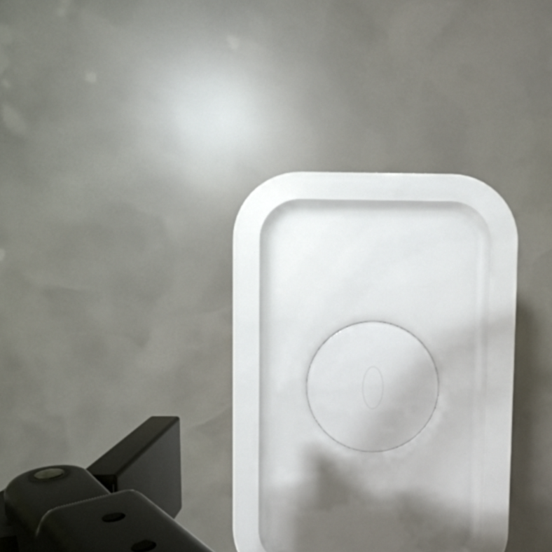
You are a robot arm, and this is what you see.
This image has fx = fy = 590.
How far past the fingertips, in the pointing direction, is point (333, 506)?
7.5 cm more.
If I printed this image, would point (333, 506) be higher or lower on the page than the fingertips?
In the image, point (333, 506) appears lower than the fingertips.
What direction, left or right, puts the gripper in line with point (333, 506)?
That's left.
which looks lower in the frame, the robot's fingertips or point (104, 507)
In the frame, point (104, 507) appears lower than the robot's fingertips.
